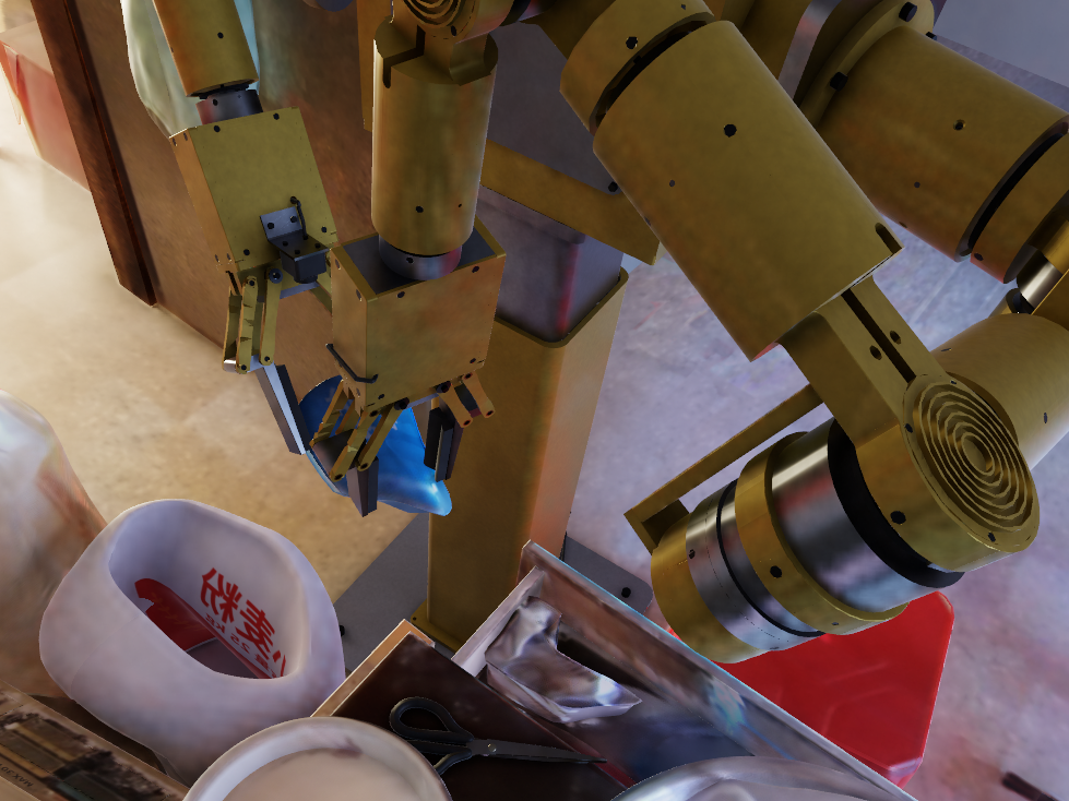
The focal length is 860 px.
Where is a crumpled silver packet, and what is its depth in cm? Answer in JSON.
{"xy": [571, 690], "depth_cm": 83.4}
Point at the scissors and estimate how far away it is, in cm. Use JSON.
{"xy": [484, 746], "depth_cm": 71.4}
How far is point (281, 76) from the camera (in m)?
1.166
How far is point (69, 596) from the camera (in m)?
0.876
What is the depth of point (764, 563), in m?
0.340
